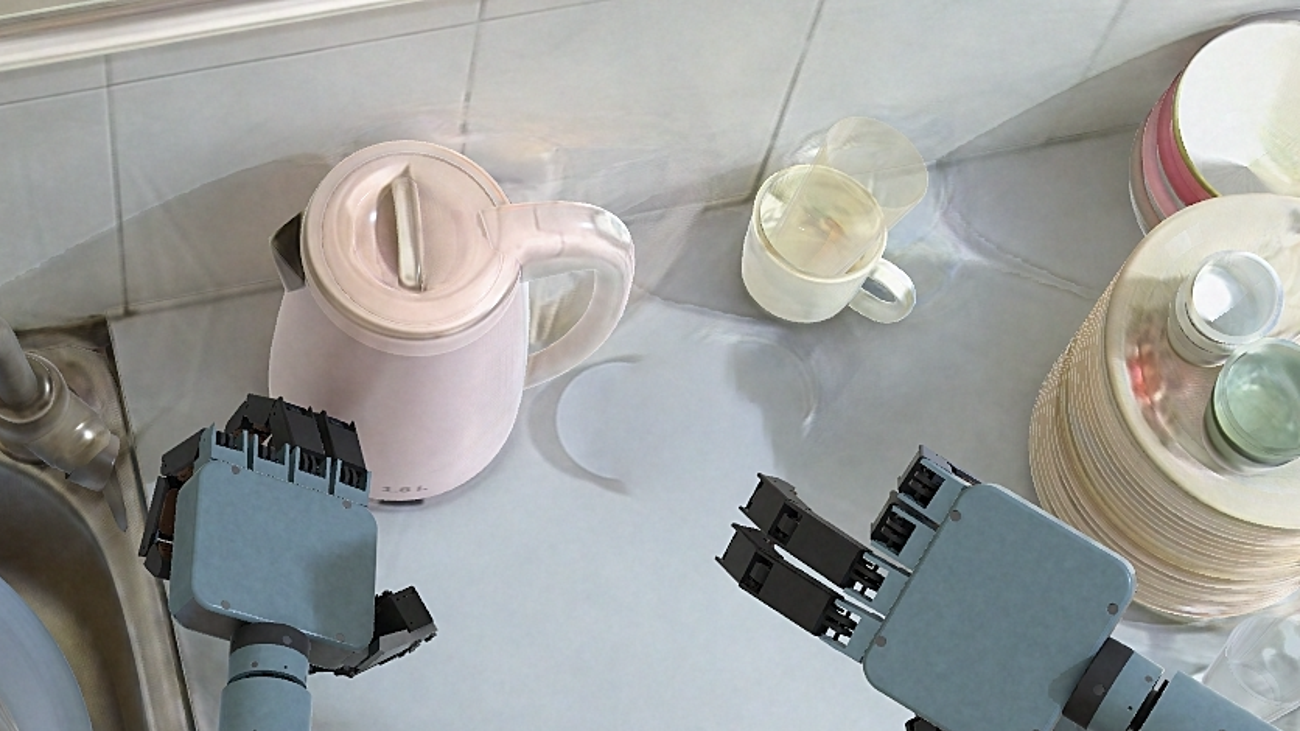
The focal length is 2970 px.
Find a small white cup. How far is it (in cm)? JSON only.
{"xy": [1229, 291], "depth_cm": 166.1}
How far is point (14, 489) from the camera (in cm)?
181.9
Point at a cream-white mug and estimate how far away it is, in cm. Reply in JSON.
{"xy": [775, 277], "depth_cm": 179.8}
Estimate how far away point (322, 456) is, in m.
1.627
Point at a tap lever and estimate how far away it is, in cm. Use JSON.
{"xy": [104, 467], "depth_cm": 174.8}
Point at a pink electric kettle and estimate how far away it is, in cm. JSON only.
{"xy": [398, 316], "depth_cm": 159.3}
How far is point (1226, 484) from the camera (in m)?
1.651
